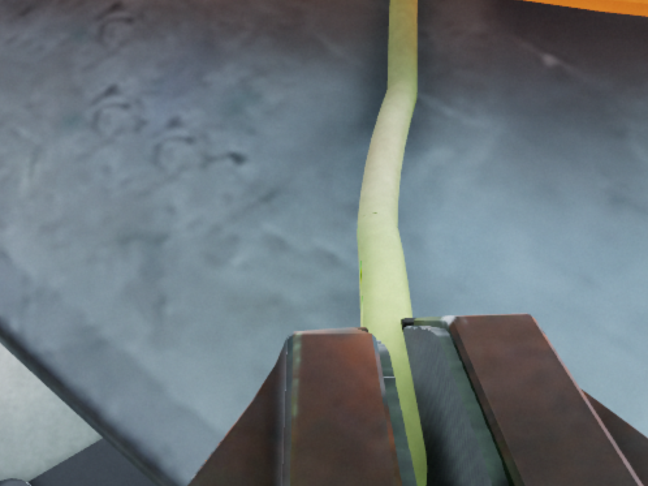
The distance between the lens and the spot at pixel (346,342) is 6.6 centimeters.
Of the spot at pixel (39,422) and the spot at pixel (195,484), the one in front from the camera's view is the spot at pixel (195,484).
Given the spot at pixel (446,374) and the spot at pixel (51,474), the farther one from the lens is the spot at pixel (51,474).
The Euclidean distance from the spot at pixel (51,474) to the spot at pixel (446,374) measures 89.3 centimeters.
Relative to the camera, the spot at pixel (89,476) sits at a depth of 86.5 centimeters.
